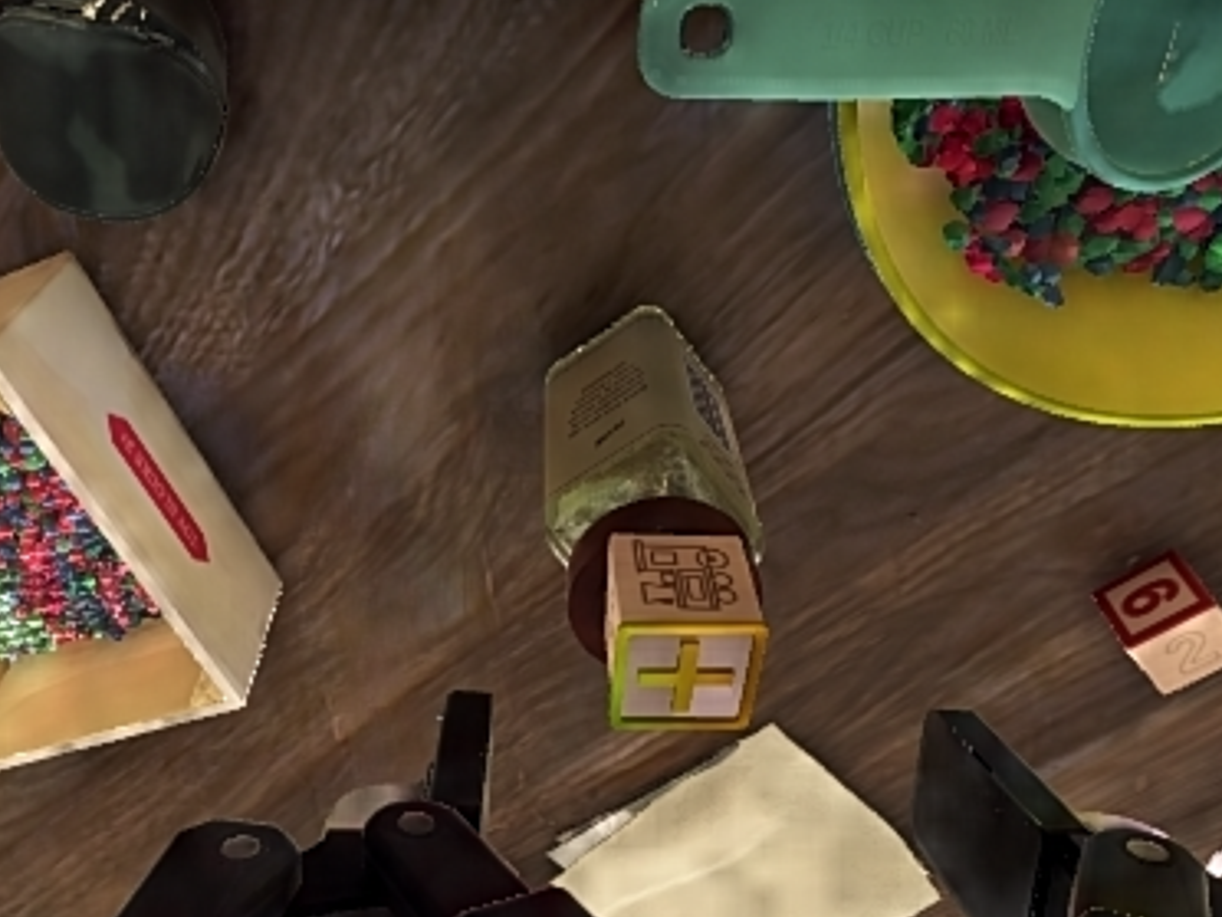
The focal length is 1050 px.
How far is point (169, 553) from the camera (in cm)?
30.9
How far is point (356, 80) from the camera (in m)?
0.272
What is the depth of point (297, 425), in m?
0.336
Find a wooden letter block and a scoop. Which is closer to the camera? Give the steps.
Wooden letter block: at (688, 593), depth ≈ 21.0 cm
Scoop: at (1154, 50), depth ≈ 23.3 cm
Depths: 21.0 < 23.3
Closer to the camera: wooden letter block
